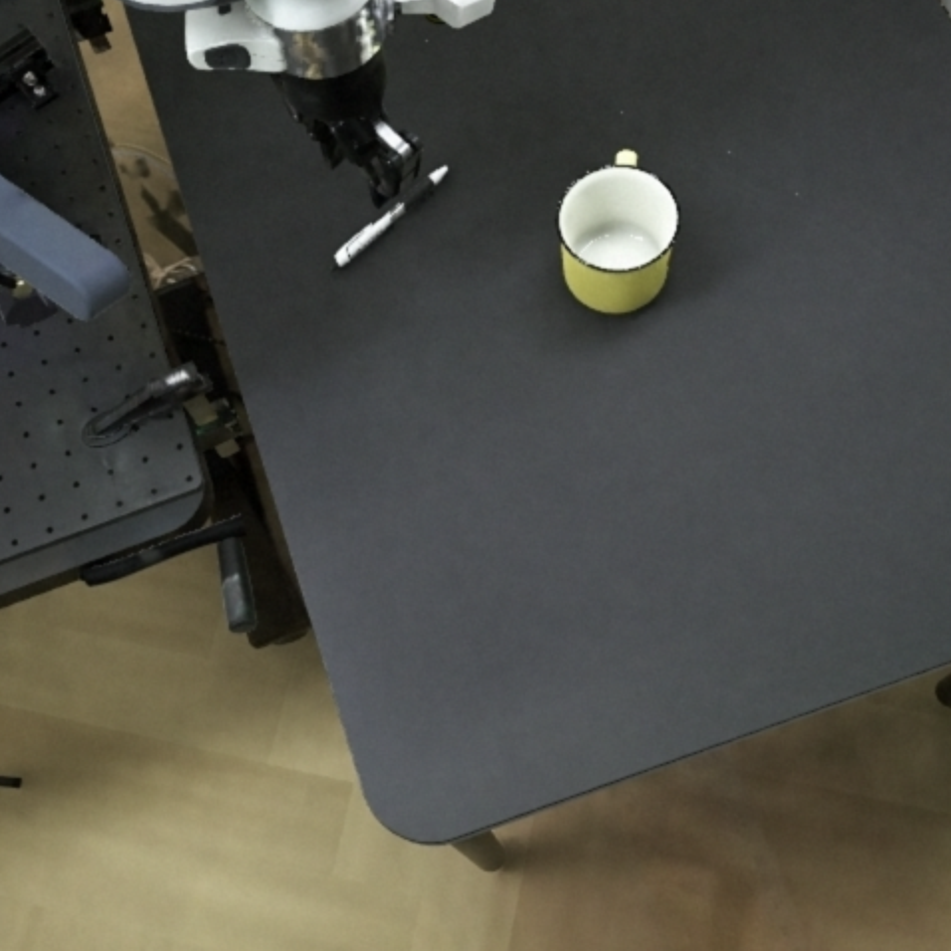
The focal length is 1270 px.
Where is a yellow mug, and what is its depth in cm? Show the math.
Location: (625, 241)
Edge pixels: (569, 284), (668, 185)
Size in pixels = sqrt((668 - 569)**2 + (284 - 185)**2) = 140 px
Physical size ~ 11.1 cm
Distance from the camera = focal length * physical size / size in pixels = 1270 * 11.1 / 140 = 100.7 cm
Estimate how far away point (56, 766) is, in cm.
172.7
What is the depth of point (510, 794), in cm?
93.5
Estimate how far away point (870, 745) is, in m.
1.63
